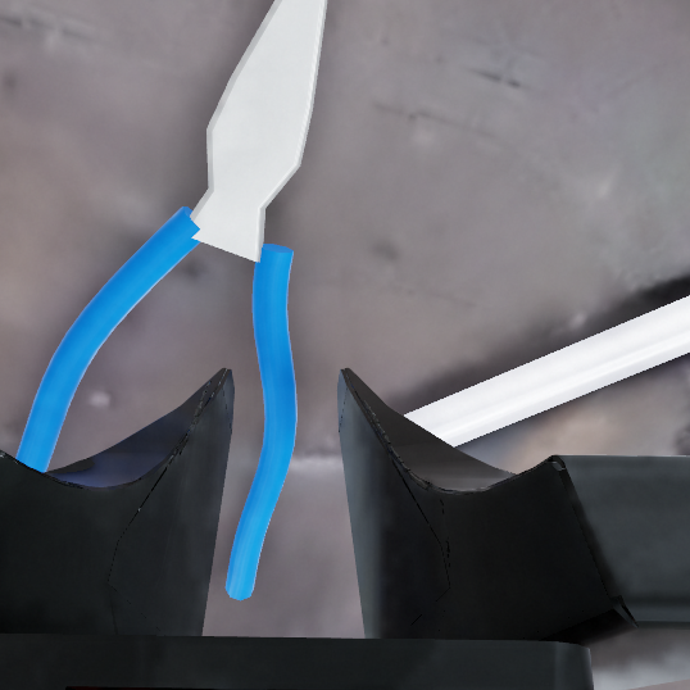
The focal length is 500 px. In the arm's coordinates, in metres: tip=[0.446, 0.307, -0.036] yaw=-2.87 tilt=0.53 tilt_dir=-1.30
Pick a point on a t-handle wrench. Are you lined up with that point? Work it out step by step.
T-handle wrench: pixel (638, 339)
Spot straight below the gripper: (285, 357)
Gap right in the image ≈ 0.101 m
Gap up in the image ≈ 0.008 m
Image right, in the arm's axes = (cos(yaw), sin(yaw)) = (cos(-2.87), sin(-2.87)) = (-0.963, -0.268)
Image up, in the arm's axes = (-sin(yaw), cos(yaw)) = (0.268, -0.963)
Move = gap right × image right + gap up × image up = 0.101 × (-0.963, -0.268) + 0.008 × (0.268, -0.963) = (-0.095, -0.035) m
New position = tip + move = (0.446, 0.307) + (-0.095, -0.035) = (0.351, 0.272) m
Distance to move = √((-0.095)² + (-0.035)²) = 0.101 m
Lined up (within 0.02 m)? 0.101 ≥ 0.02, so no
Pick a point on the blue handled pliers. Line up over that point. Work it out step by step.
Blue handled pliers: pixel (237, 130)
Spot straight below the gripper: (285, 357)
Gap right in the image ≈ -0.012 m
Gap up in the image ≈ 0.062 m
Image right, in the arm's axes = (cos(yaw), sin(yaw)) = (cos(-2.87), sin(-2.87)) = (-0.963, -0.268)
Image up, in the arm's axes = (-sin(yaw), cos(yaw)) = (0.268, -0.963)
Move = gap right × image right + gap up × image up = -0.012 × (-0.963, -0.268) + 0.062 × (0.268, -0.963) = (0.028, -0.056) m
New position = tip + move = (0.446, 0.307) + (0.028, -0.056) = (0.474, 0.251) m
Distance to move = √(0.028² + (-0.056)²) = 0.063 m
Lined up before the move (within 0.02 m)? 0.063 ≥ 0.02, so no
